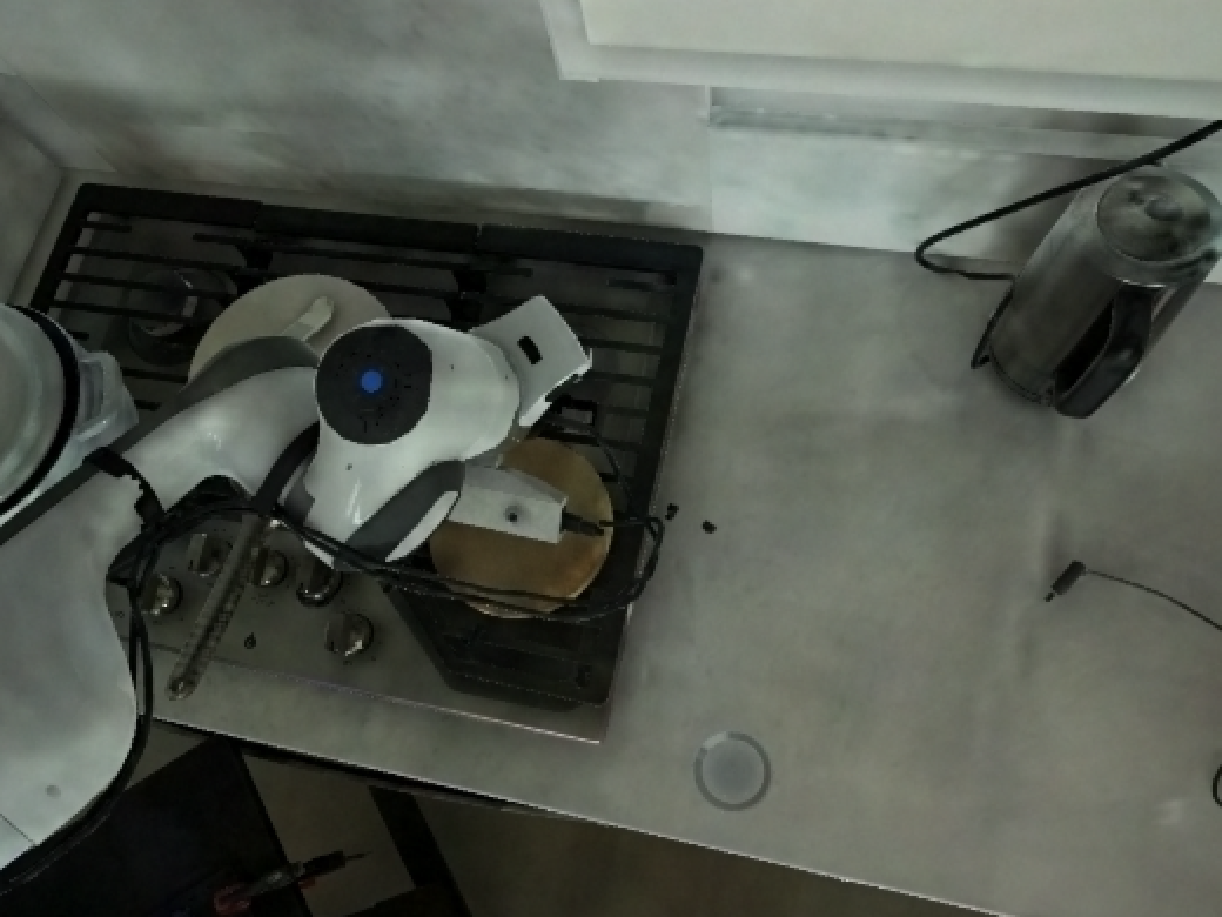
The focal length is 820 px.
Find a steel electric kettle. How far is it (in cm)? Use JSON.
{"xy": [1103, 269], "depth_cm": 62.8}
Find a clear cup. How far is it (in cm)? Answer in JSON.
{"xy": [732, 777], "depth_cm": 74.5}
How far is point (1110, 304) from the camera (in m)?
0.648
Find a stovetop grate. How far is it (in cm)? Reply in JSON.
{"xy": [410, 233], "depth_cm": 89.3}
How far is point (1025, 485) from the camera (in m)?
0.780
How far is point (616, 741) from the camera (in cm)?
76.9
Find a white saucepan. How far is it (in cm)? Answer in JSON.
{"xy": [226, 598], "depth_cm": 68.2}
